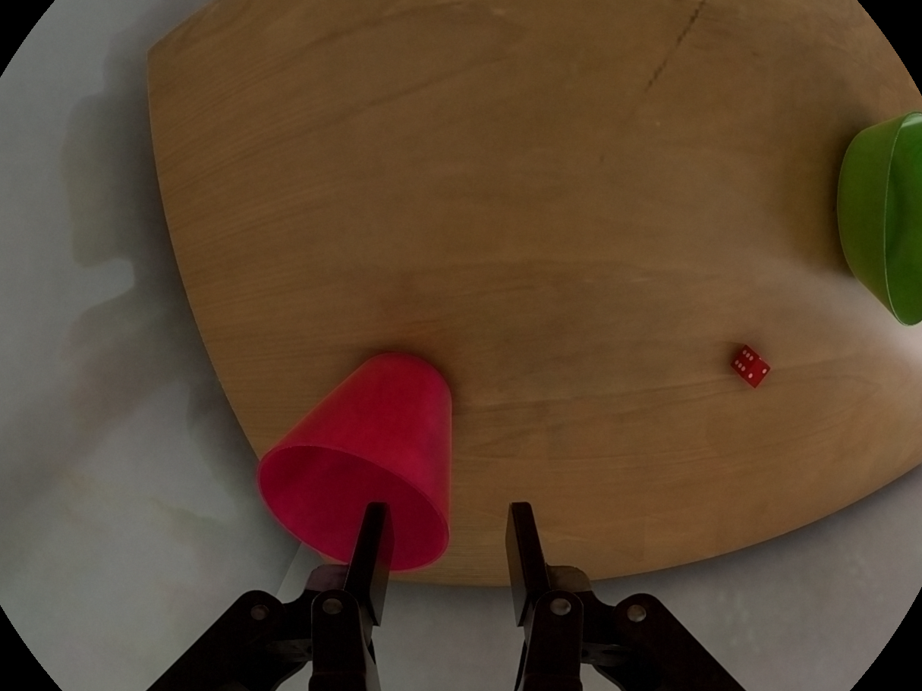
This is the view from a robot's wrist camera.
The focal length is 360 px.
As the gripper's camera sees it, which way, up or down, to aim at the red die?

up

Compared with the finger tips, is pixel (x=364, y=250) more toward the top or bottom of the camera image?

top

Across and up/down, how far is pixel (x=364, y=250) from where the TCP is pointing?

4.1 cm left, 8.5 cm up

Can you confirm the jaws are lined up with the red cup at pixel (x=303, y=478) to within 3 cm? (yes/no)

no

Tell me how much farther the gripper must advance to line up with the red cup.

3.2 cm

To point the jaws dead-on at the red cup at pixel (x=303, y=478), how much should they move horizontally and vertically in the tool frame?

6.8 cm left, 1.2 cm down

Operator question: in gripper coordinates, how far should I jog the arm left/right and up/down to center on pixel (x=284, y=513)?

7.2 cm left, 1.8 cm down

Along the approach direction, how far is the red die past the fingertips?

4.3 cm

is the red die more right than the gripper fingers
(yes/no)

yes

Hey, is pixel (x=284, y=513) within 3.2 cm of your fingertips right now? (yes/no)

no

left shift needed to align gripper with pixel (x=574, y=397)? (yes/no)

no

